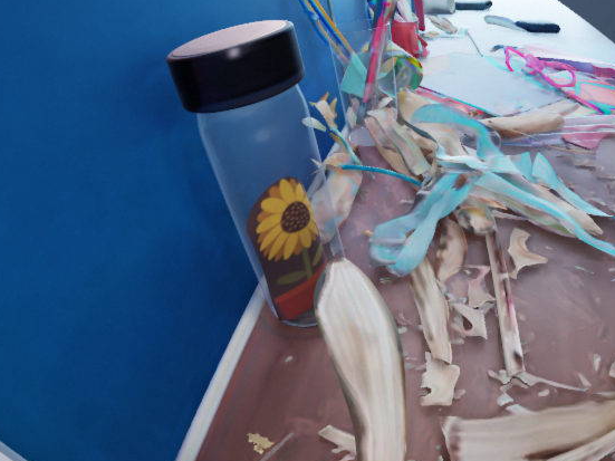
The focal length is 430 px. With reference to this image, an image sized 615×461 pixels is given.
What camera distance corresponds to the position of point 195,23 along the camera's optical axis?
26.0 cm

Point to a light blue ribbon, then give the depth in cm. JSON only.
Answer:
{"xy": [392, 231], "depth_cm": 31.2}

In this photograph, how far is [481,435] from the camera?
0.636ft

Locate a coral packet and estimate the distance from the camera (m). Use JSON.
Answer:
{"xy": [587, 93], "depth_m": 0.495}

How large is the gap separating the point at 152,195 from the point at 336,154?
0.270m

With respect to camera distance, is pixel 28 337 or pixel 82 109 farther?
pixel 82 109

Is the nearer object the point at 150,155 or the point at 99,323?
the point at 99,323

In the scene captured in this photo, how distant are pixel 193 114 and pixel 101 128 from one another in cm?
8.1

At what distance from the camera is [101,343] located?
0.619 feet

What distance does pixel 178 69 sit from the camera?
7.41 inches

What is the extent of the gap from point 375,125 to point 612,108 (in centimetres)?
32.9

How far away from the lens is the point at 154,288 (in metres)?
0.229

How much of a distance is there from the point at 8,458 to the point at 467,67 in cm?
73.9

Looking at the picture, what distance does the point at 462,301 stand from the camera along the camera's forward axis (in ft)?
0.891

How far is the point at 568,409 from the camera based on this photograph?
0.624 ft

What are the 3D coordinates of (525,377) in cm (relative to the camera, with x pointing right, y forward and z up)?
(12.6, 21.8, -8.4)

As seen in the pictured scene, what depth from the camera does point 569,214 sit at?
29.6cm

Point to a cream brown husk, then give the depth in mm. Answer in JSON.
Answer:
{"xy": [567, 454], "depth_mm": 165}

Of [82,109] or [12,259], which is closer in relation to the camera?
[12,259]

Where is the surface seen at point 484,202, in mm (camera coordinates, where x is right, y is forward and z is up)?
(133, 306, 22)
